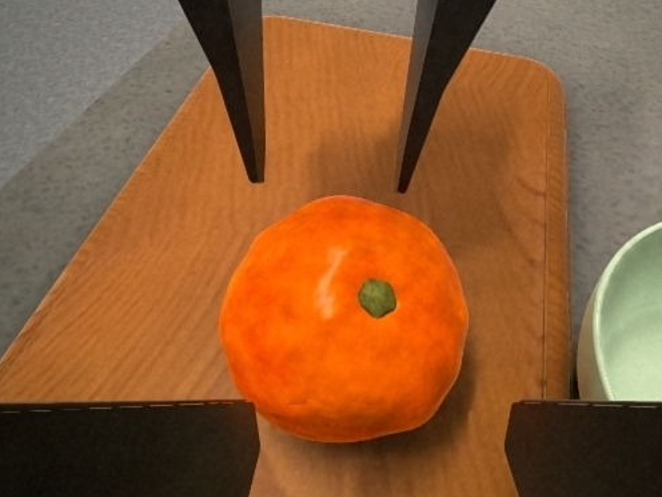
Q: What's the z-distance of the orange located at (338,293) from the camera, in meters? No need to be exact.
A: I'd estimate 0.11 meters.
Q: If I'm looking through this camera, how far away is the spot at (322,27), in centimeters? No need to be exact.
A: The spot at (322,27) sits about 33 centimeters away.
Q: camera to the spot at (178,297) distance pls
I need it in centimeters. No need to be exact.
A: Approximately 20 centimeters.
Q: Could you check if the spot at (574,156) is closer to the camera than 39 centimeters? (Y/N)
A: Y.
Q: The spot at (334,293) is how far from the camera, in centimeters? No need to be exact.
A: The depth is 11 centimeters.
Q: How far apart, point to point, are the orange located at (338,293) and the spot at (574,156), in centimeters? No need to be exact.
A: Around 23 centimeters, point to point.
